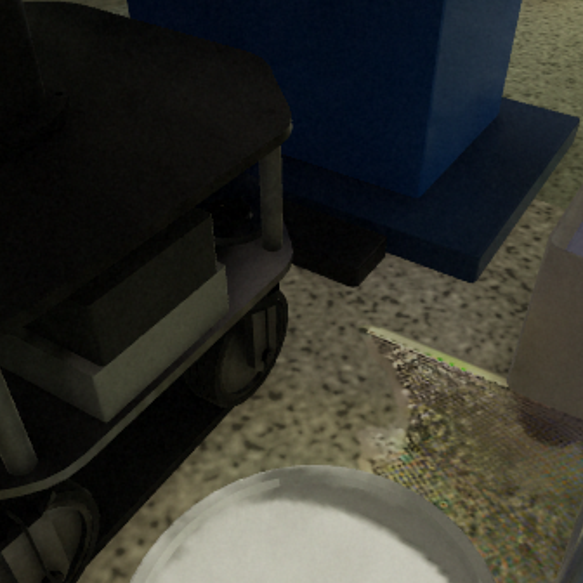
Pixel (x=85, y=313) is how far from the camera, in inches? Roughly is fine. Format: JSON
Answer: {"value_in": 18}
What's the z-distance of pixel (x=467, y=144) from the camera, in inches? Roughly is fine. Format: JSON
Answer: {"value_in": 51}
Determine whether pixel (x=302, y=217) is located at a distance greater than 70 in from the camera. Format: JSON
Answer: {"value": false}
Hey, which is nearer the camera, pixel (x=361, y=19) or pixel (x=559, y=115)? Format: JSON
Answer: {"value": "pixel (x=361, y=19)"}
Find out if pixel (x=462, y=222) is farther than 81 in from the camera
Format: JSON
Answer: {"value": false}
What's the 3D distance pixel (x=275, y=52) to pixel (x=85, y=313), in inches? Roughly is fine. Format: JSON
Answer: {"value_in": 32}
